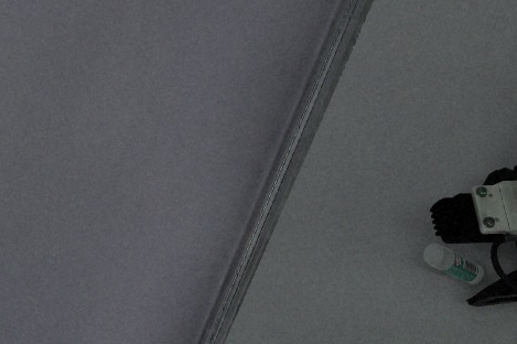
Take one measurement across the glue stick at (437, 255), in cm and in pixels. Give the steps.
True span ≈ 2.7 cm
Opposite edges: (424, 249), (453, 263)
Span in pixels = √((453 − 424)² + (263 − 249)²) = 32 px
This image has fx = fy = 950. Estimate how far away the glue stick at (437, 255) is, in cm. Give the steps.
Depth = focal length × true span ÷ span in pixels = 950 × 2.7 ÷ 32 = 80.2 cm
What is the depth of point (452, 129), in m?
0.911
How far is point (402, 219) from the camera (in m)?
0.924
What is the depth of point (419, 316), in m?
0.890
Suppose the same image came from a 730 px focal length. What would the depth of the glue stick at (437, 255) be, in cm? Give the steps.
Depth = focal length × true span ÷ span in pixels = 730 × 2.7 ÷ 32 = 61.6 cm
